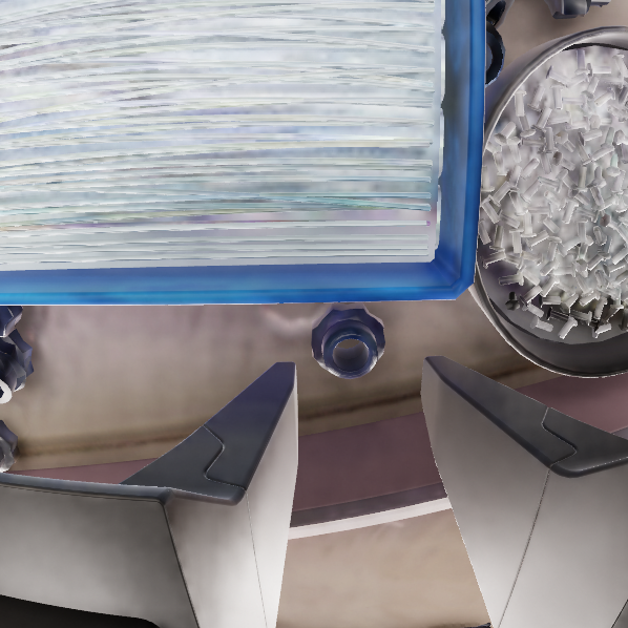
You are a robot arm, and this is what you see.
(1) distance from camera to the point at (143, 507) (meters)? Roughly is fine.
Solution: 0.03 metres
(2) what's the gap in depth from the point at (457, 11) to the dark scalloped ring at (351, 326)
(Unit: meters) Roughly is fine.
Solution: 0.05 metres
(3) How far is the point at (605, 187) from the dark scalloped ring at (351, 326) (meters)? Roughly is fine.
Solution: 0.07 metres
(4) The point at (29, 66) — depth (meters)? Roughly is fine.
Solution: 0.07 metres
